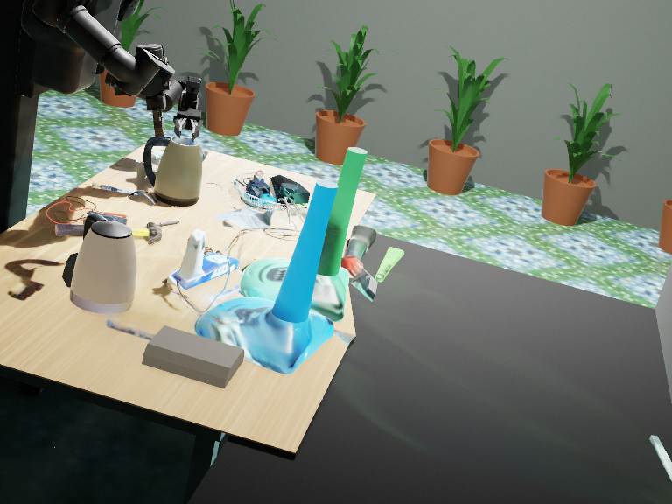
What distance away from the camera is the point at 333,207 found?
296.5 centimetres

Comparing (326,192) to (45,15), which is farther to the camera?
(45,15)

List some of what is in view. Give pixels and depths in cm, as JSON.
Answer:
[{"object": "blue-grey cloth", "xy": [253, 220], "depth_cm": 350.5}, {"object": "grey-brown case", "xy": [213, 363], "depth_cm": 249.3}, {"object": "kettle", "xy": [87, 278], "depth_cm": 267.2}]

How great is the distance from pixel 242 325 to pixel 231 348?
0.424 feet

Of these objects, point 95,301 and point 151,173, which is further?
point 151,173

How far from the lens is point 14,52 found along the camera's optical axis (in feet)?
10.741

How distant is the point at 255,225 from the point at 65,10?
2.982 feet

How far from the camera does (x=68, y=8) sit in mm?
2982

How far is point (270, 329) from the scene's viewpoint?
268.4cm

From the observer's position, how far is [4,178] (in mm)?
3420

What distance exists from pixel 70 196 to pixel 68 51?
1.504 feet

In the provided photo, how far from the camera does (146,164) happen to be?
3502 millimetres

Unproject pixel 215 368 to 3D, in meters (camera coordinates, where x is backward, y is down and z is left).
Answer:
(-2.488, 0.268, 0.276)

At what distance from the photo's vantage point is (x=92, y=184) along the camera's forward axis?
11.487 ft

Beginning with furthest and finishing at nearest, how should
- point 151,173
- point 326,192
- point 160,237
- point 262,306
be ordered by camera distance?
point 151,173 > point 160,237 > point 262,306 > point 326,192

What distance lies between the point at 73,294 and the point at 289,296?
0.540 m

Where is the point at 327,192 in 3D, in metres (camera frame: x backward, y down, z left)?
(-2.583, -0.143, 0.020)

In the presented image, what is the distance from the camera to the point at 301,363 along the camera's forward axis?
2.676m
